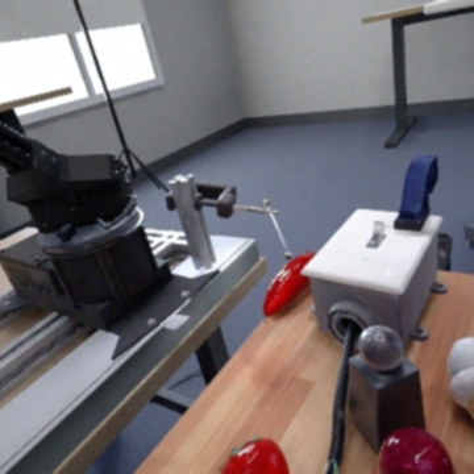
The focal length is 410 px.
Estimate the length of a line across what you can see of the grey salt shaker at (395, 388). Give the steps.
Physical size ≈ 4.4 cm
Endpoints: (349, 394), (421, 386)
Size in pixels = √((421 − 349)² + (394 − 386)²) = 72 px
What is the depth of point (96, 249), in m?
0.36
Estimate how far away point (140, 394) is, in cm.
35.8
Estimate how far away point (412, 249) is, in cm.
32.1
